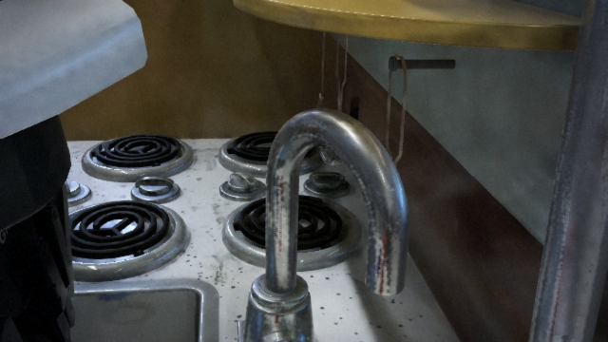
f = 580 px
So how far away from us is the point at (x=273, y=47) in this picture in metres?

Close to 0.773 m.

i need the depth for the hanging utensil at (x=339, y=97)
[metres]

0.562 m.

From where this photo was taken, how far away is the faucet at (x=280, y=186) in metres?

Estimated at 0.317 m.

